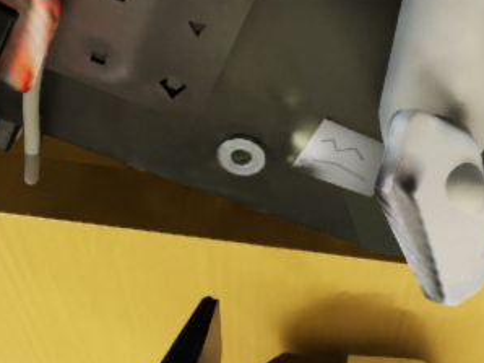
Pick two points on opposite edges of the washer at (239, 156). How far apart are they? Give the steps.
True size ≈ 2.0 cm
Edge pixels: (216, 156), (265, 156)
Size in the image = 265 − 216 = 49 px
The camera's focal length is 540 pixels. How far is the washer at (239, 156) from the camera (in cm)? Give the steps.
Distance from the camera = focal length × true size / size in the image = 540 × 2.0 / 49 = 22.0 cm
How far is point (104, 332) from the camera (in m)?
0.310
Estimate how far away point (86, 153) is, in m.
0.373
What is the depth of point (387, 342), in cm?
31.6
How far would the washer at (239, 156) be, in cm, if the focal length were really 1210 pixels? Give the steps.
Distance from the camera = focal length × true size / size in the image = 1210 × 2.0 / 49 = 49.4 cm
